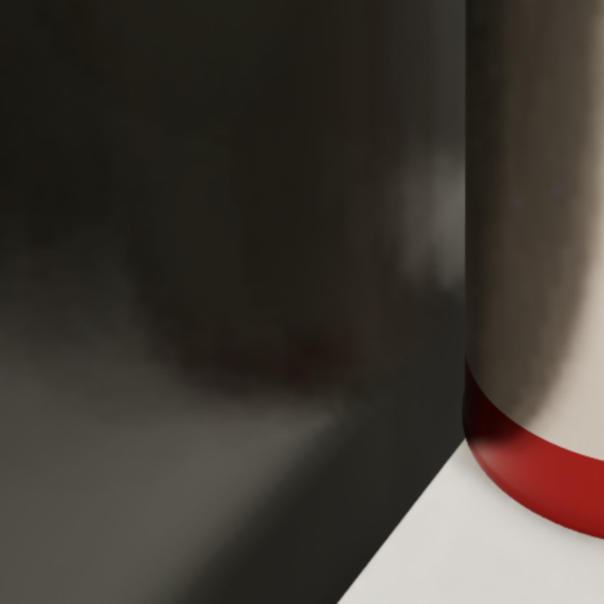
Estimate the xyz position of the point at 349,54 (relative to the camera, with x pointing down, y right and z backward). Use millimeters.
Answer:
(-47, 9, -256)

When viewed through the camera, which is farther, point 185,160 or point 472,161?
point 472,161

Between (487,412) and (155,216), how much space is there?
0.104m

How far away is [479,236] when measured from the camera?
269 mm

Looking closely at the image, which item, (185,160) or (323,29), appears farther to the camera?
(323,29)

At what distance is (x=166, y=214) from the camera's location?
21.6 cm

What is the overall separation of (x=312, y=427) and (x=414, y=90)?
7.4 cm

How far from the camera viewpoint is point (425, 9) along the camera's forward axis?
28.0cm

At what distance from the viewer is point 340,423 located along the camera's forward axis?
29.0cm

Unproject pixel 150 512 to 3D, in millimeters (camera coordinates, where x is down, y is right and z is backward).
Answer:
(36, -26, -232)

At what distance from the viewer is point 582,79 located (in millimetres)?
225

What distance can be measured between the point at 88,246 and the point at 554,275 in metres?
0.093

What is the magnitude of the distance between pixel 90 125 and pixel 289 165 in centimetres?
5.8

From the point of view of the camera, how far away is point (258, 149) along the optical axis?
235 millimetres

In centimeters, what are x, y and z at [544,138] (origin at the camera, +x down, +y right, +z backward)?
(-2.9, 4.3, -23.7)

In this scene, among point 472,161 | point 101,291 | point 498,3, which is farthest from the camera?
point 472,161

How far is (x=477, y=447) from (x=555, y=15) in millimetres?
111

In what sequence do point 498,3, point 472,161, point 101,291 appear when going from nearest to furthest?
1. point 101,291
2. point 498,3
3. point 472,161

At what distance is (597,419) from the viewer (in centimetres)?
26.0

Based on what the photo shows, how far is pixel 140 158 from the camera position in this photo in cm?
20.7

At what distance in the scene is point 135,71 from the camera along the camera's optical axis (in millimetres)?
201

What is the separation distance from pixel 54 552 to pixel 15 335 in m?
0.039
